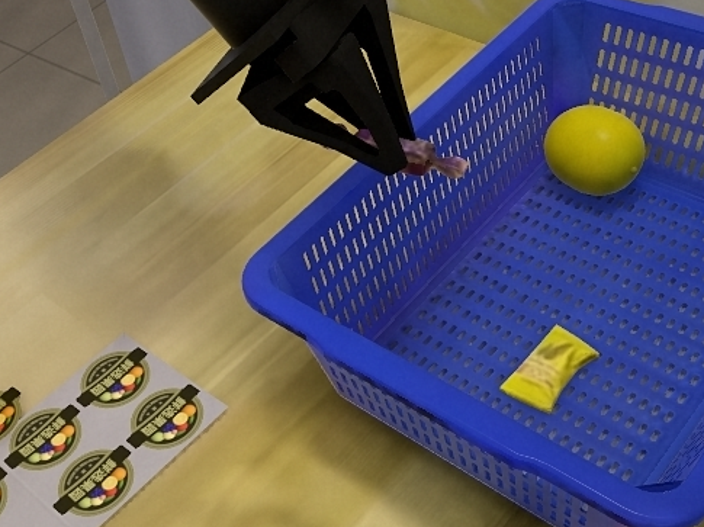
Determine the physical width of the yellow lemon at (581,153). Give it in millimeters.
69 mm

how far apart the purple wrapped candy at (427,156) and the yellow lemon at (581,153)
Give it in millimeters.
180 mm

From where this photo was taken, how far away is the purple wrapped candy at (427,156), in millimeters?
458 mm

